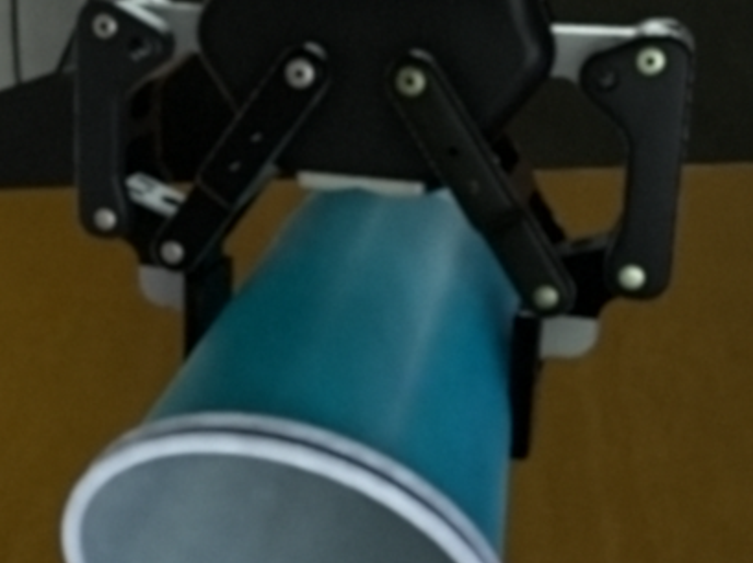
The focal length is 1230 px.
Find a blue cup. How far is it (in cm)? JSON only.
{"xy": [337, 530], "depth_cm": 32.2}
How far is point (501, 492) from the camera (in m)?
0.27
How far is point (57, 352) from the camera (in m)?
0.45
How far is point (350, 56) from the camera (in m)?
0.28
